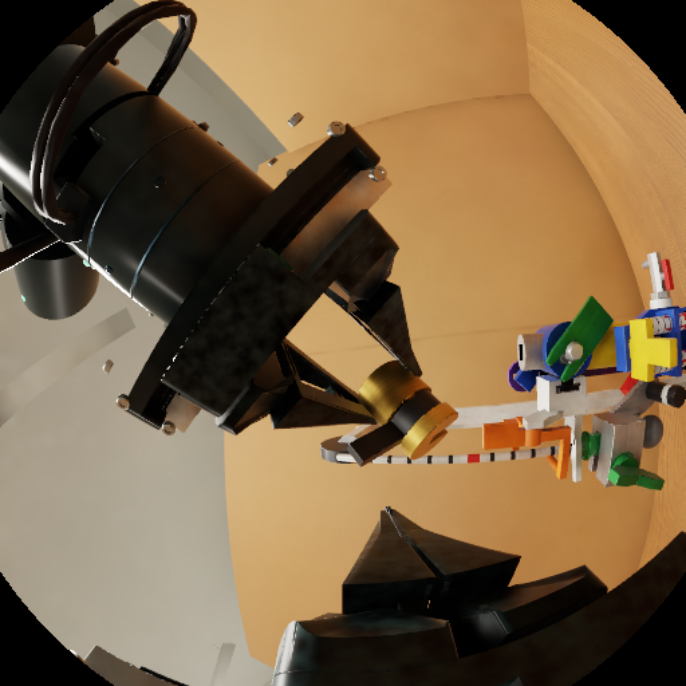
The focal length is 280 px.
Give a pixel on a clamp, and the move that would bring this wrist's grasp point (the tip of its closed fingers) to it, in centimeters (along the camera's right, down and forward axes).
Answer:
[627,436], offset (15.2, -0.9, 1.0)

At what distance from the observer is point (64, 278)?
80 millimetres

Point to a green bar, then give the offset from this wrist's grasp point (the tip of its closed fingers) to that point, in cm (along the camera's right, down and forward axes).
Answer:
(578, 330), offset (11.2, -7.1, 2.7)

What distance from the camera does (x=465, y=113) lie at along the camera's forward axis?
0.55 meters

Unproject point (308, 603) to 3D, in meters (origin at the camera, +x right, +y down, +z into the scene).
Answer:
(-0.079, 0.604, 0.459)

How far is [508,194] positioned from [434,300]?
294 mm

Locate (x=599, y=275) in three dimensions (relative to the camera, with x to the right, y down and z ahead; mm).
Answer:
(472, -124, 361)

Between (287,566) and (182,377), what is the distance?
2.219 feet

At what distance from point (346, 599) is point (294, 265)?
0.07 metres

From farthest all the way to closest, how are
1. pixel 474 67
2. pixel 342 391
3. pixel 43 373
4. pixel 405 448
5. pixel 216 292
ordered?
pixel 43 373 → pixel 474 67 → pixel 342 391 → pixel 405 448 → pixel 216 292

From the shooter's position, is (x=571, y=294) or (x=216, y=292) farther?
(x=571, y=294)

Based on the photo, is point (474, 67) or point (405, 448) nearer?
point (405, 448)

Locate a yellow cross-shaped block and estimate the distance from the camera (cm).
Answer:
(641,328), 8.2 cm

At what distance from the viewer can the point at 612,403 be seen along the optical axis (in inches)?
7.88

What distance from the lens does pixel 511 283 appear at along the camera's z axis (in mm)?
441

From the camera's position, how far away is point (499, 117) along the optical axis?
503 mm

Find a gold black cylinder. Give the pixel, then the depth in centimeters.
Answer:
(398, 407), 11.1 centimeters

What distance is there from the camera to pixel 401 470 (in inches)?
18.09

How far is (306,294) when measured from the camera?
0.07 metres

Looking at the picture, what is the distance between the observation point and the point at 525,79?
0.43m

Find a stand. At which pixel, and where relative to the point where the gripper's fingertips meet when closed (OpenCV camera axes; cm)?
(440,458), offset (4.8, 1.2, 7.9)

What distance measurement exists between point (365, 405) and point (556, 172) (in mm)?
683
